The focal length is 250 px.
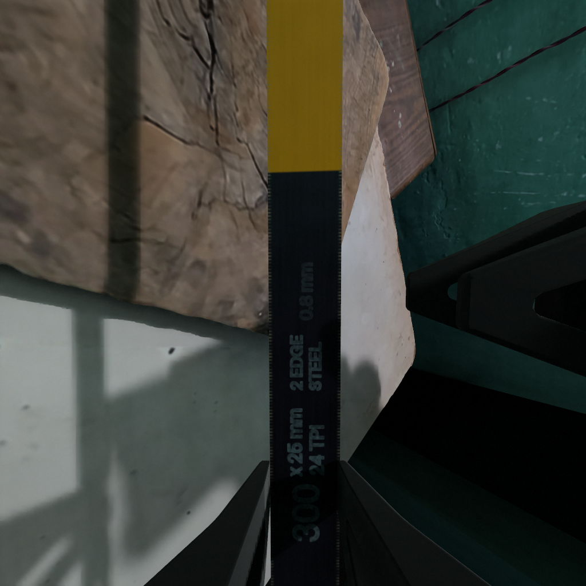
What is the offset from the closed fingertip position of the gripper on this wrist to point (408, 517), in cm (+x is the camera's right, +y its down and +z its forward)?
(55.0, 101.7, 110.0)

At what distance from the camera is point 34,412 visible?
0.392ft

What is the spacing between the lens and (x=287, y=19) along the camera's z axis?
0.074m

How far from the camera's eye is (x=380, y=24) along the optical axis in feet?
0.968

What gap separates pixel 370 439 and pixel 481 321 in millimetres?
1575

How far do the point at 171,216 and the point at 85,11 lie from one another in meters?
0.083

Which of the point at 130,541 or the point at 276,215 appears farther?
the point at 130,541

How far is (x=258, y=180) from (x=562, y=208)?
5.82 inches

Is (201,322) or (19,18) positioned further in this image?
(201,322)

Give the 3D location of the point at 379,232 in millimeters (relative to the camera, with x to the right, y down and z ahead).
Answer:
(109, -76, 309)

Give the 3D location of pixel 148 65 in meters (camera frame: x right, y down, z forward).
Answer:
(-0.068, -0.107, 0.116)

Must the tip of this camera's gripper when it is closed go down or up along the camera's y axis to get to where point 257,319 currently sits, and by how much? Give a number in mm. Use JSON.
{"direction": "up", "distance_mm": 44}

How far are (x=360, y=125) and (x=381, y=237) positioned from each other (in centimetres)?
13.4

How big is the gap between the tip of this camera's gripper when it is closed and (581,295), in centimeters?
12.4

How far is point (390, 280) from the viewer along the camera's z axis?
0.333 m

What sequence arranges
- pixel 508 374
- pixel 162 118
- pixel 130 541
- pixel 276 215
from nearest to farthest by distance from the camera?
pixel 276 215, pixel 162 118, pixel 130 541, pixel 508 374

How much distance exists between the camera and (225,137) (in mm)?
143

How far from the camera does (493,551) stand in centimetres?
86.0

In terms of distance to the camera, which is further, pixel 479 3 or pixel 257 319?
pixel 479 3

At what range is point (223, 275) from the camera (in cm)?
14.8

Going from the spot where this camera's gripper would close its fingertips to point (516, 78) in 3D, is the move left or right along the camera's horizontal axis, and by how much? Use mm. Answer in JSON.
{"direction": "right", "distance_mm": 294}

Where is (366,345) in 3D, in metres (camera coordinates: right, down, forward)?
(0.091, 0.065, 0.305)

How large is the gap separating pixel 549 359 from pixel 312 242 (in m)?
0.067

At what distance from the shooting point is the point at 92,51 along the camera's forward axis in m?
0.103

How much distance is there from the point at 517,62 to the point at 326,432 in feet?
1.609

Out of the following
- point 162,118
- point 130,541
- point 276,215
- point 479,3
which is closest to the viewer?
point 276,215

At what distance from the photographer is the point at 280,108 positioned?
7.5 centimetres
